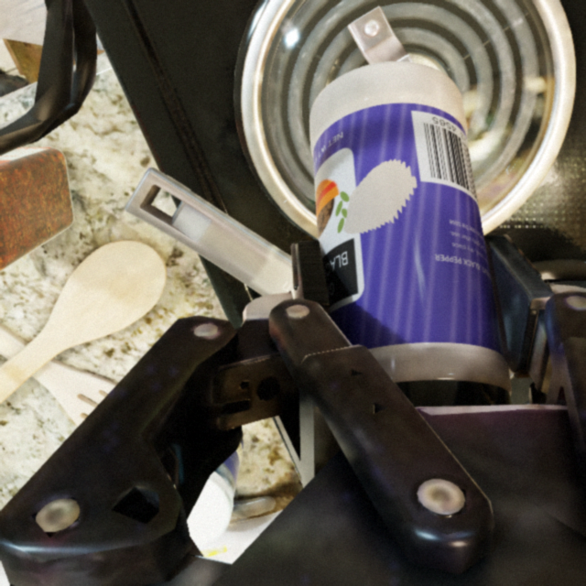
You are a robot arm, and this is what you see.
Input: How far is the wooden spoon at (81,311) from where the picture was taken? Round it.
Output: approximately 45 cm
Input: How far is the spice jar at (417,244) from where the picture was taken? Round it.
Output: approximately 14 cm
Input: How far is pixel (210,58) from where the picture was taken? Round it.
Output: approximately 34 cm
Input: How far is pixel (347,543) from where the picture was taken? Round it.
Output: approximately 8 cm
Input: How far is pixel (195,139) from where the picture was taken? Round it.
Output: approximately 36 cm
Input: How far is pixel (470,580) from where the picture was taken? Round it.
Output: approximately 7 cm
